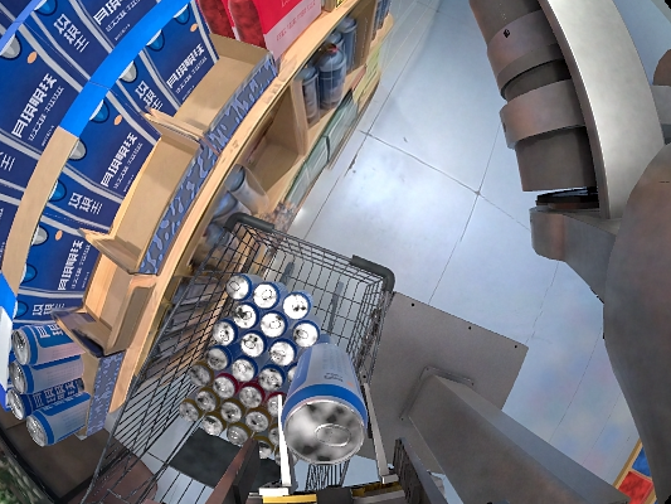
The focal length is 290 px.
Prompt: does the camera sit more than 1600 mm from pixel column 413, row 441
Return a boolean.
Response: false

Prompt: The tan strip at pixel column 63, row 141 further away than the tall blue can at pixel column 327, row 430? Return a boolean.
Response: true

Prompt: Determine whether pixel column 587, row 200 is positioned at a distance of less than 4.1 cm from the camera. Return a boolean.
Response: false

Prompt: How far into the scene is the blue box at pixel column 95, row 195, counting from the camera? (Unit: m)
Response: It's roughly 0.347 m from the lens.

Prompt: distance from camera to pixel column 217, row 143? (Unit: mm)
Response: The depth is 410 mm.

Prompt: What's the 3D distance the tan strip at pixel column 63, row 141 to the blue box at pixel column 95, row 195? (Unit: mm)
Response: approx 110 mm

